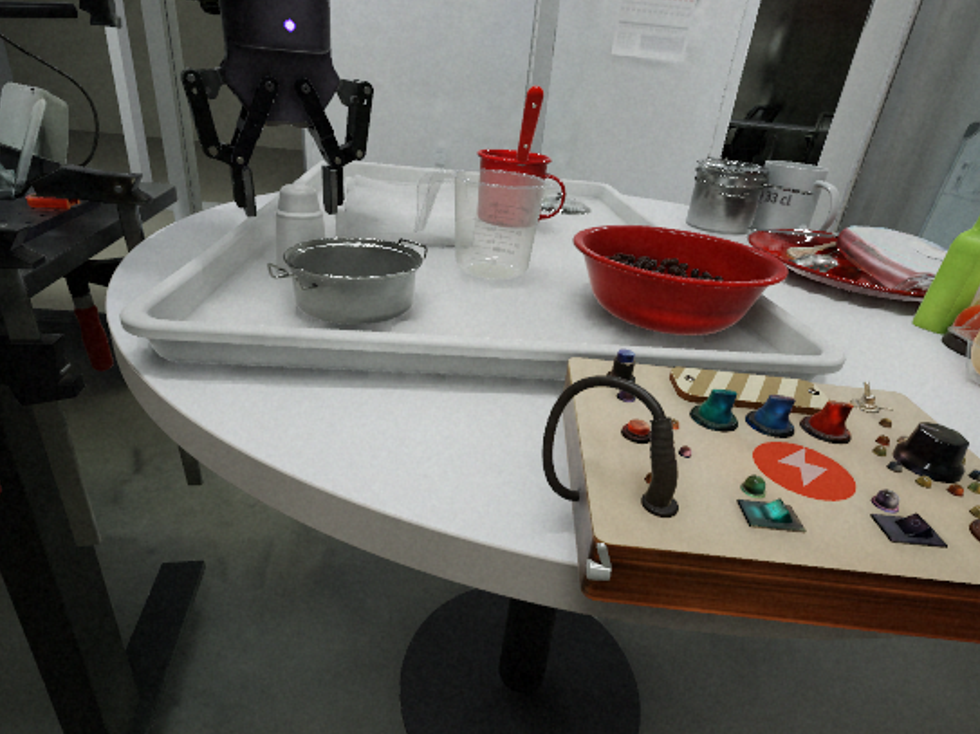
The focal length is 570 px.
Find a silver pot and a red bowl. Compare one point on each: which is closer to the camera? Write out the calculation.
Silver pot: pixel (361, 273), depth ~ 47.2 cm
Red bowl: pixel (656, 300), depth ~ 40.6 cm
Compare the depths: 40.6 < 47.2
Closer: red bowl
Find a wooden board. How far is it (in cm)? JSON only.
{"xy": [825, 467], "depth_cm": 25.4}
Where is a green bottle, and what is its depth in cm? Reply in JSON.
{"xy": [961, 260], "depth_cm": 48.7}
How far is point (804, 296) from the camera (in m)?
0.578
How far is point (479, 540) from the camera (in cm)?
23.6
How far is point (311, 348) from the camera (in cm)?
33.6
